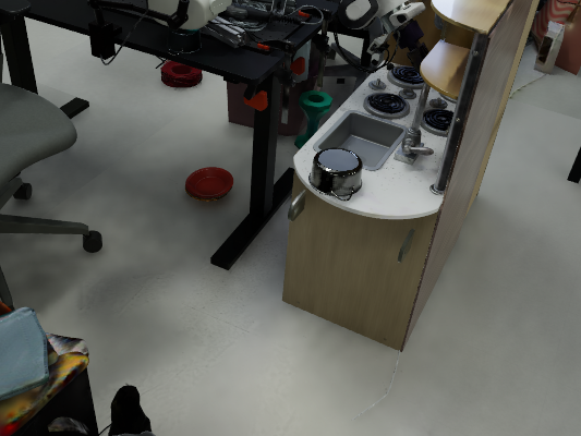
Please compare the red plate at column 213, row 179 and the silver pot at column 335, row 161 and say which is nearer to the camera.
the silver pot
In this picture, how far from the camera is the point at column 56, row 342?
4.3 feet
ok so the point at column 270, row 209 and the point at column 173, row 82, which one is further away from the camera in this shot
the point at column 173, row 82
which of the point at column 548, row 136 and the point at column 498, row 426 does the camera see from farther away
the point at column 548, row 136
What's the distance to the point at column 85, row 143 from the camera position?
8.7 feet
